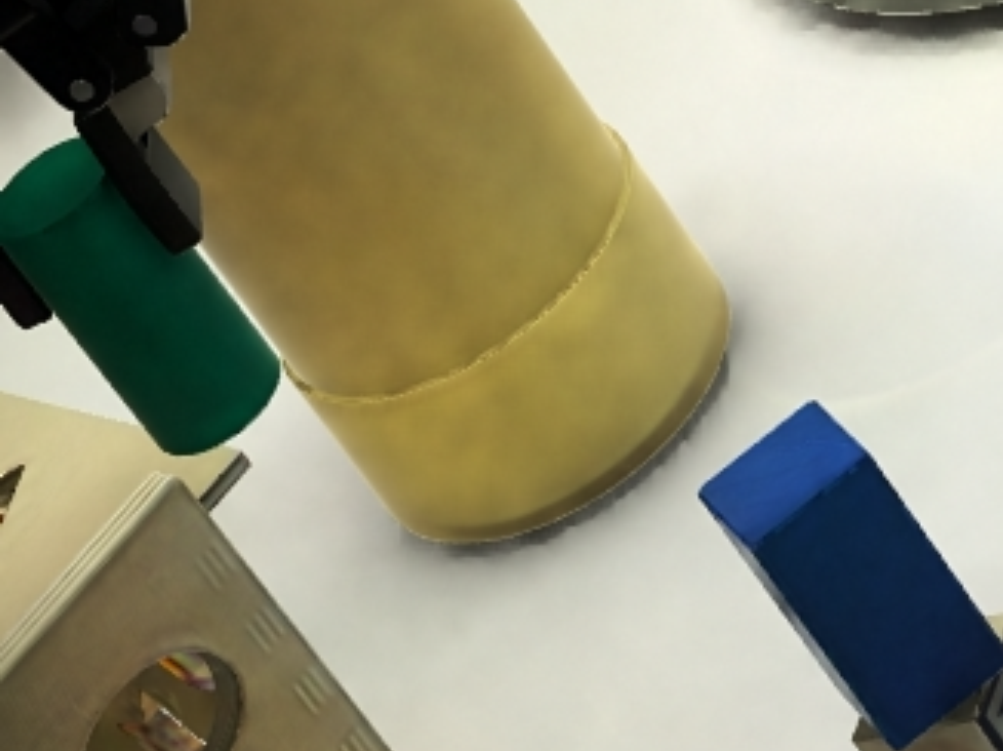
How far from the camera would you say the blue block at column 884, row 669 is (centimetres)? Just the number. Answer: 148
Ignore everything else; how wide is the blue block at column 884, row 669 (centimetres)? Just the number. Answer: 3
Give an estimate of the overall length of the blue block at column 884, row 669. Report lengths in centimetres. Just the number. Answer: 6
